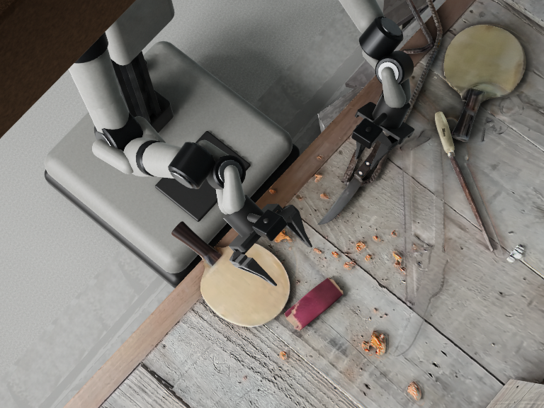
[request] Am I right that the flat maroon block at column 297, row 316 is wider than 0.23 feet? (Y/N)
[reply] N
[request] How far into the scene is the table tennis paddle at column 469, row 66, counting from the camera?
[reply] 8.6 feet
[request] What would the flat maroon block at column 297, row 316 measure tip to tip?
[reply] 0.4 feet
[request] I'd like to know the distance between the long thin metal rod at column 431, row 59 and the small orange scrap at column 376, row 338.
[reply] 1.9 feet
